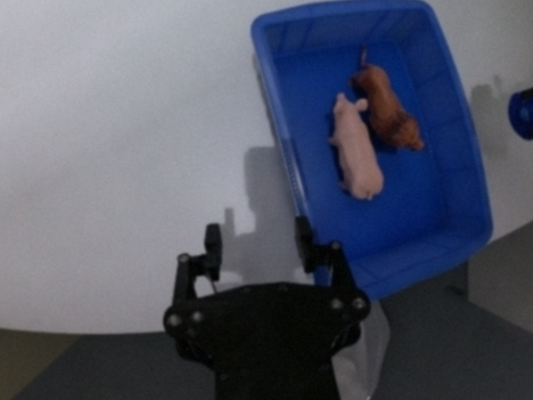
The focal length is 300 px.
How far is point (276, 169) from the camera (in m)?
0.284
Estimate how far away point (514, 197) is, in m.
0.290
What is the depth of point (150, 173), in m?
0.281
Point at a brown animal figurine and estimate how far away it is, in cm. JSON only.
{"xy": [375, 83], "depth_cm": 23.8}
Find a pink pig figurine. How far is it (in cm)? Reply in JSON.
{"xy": [358, 154], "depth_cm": 23.7}
